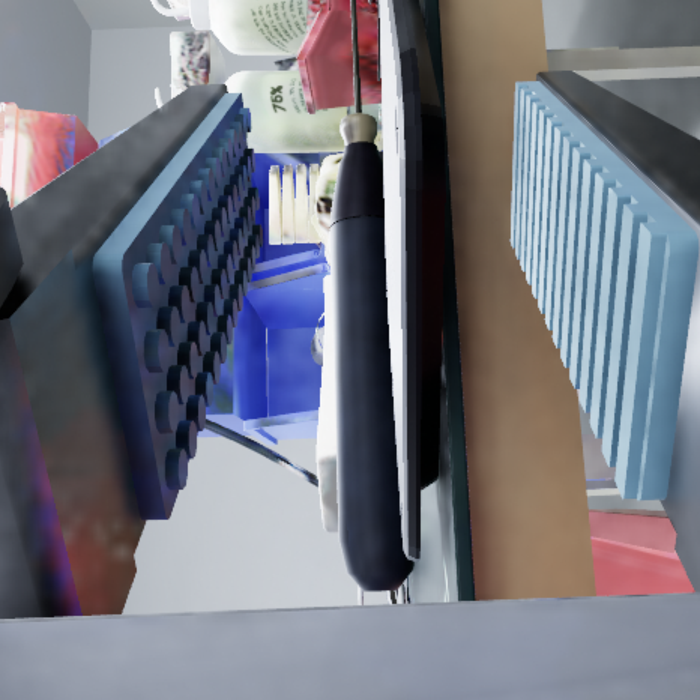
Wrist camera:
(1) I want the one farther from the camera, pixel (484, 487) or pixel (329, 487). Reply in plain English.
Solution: I think pixel (329, 487).
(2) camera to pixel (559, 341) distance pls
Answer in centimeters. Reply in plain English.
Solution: Roughly 8.8 cm.
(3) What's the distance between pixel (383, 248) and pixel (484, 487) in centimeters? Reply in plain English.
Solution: About 25.4 cm, straight-line.
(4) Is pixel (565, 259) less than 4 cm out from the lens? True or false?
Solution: false
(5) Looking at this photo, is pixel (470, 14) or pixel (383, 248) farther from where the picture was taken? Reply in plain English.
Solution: That's pixel (383, 248).
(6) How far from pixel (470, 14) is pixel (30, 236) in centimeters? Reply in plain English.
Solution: The distance is about 13.7 cm.
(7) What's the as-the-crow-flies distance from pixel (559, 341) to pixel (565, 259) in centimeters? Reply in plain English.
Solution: My estimate is 0.9 cm.
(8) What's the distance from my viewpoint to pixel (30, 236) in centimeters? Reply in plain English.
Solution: Depth: 5.8 cm.
